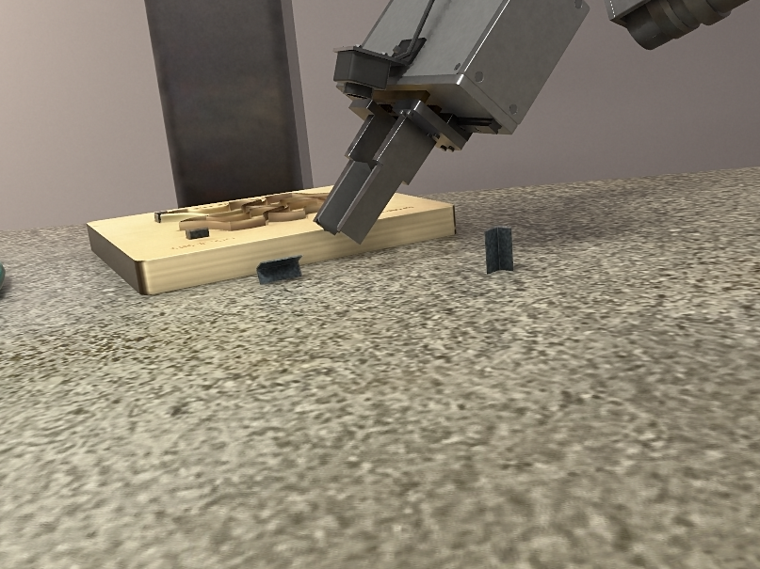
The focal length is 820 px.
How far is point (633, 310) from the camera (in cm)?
36.4
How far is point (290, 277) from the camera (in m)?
0.46
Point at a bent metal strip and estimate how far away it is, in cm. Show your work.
Location: (270, 273)
Edges: (257, 274), (299, 265)
Apparent size = sqrt((299 - 257)^2 + (274 - 265)^2) = 43 px
Actual size: about 2.5 cm
Depth = focal length * actual size / apparent size = 820 * 2.5 / 43 = 47.7 cm
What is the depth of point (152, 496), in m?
0.23
